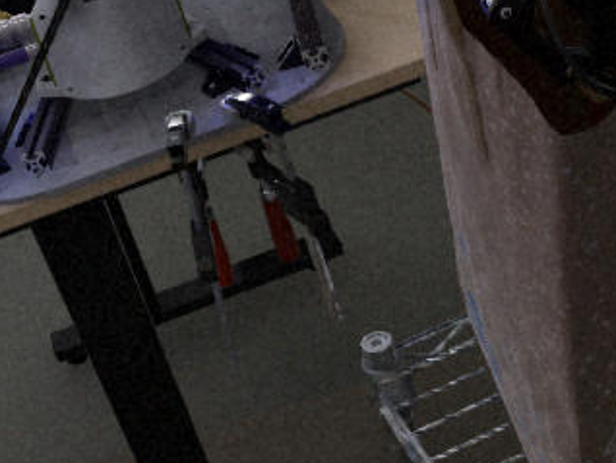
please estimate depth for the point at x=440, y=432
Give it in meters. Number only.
2.21
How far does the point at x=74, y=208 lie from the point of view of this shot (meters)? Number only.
1.22
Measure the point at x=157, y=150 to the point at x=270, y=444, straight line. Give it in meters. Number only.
1.22
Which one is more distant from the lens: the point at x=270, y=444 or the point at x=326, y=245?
point at x=326, y=245
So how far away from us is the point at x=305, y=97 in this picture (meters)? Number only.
1.19
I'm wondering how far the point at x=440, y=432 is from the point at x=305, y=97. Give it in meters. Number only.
1.16
